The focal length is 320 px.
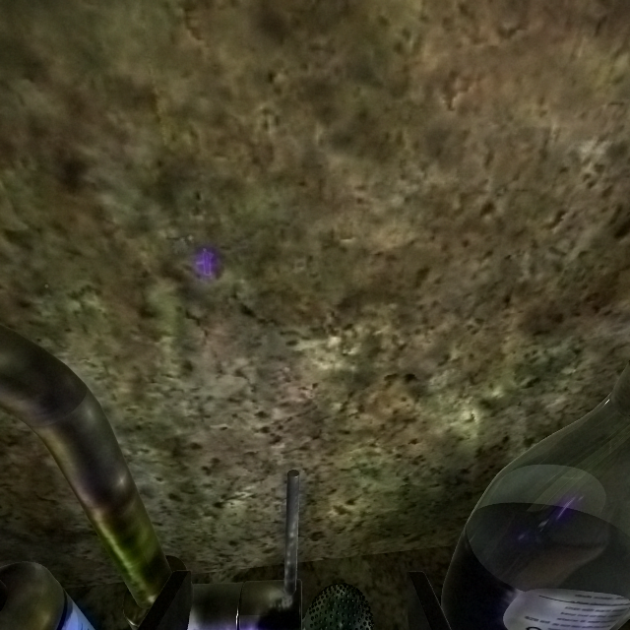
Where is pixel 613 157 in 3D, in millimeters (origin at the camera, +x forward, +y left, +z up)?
(159, -147, 78)

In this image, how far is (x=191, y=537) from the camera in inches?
10.87

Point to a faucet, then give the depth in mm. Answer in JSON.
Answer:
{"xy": [101, 495], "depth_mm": 148}

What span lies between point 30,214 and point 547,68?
236 millimetres

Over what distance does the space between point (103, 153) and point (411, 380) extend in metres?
0.206

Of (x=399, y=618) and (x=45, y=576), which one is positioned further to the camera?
(x=399, y=618)

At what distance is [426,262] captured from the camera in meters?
0.176

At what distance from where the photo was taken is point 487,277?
0.605ft

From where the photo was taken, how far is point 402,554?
0.320 meters

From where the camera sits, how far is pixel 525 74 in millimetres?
139

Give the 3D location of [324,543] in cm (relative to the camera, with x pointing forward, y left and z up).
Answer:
(30.1, -0.9, -21.2)

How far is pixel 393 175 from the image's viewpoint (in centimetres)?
15.4

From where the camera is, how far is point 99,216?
0.149 metres

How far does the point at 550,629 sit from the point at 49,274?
0.357 m

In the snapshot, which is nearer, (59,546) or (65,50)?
(65,50)

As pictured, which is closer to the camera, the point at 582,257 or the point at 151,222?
the point at 151,222

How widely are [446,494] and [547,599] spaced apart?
0.096 meters

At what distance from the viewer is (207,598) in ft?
0.728
